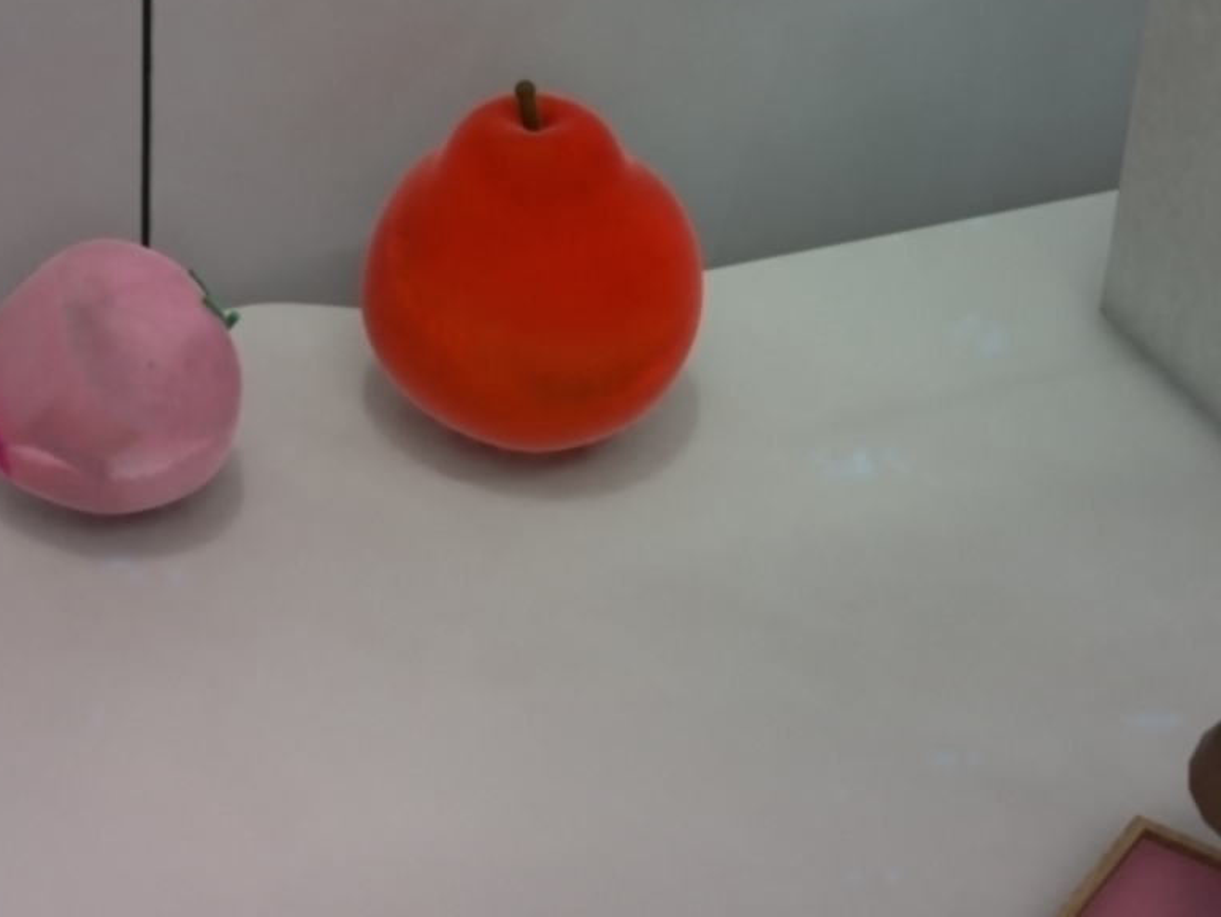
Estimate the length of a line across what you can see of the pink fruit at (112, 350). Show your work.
True size ≈ 6.5 cm
Edges: (107, 513), (116, 239)
Size in pixels = sqrt((116 - 107)^2 + (513 - 239)^2) = 274 px
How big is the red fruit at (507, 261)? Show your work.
True size ≈ 8.5 cm
Edges: (414, 165), (650, 407)
Size in pixels = sqrt((650 - 414)^2 + (407 - 165)^2) = 338 px
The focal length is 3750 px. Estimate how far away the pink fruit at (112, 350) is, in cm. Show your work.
Depth = focal length * true size / size in pixels = 3750 * 6.5 / 274 = 89.0 cm
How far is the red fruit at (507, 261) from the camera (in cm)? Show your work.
Depth = focal length * true size / size in pixels = 3750 * 8.5 / 338 = 94.3 cm
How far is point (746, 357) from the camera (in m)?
0.99
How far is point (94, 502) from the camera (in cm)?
88.5
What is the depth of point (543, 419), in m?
0.91
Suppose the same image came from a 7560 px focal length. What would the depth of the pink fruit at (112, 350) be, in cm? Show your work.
Depth = focal length * true size / size in pixels = 7560 * 6.5 / 274 = 179.3 cm
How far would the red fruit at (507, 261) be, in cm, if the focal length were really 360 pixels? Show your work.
Depth = focal length * true size / size in pixels = 360 * 8.5 / 338 = 9.1 cm
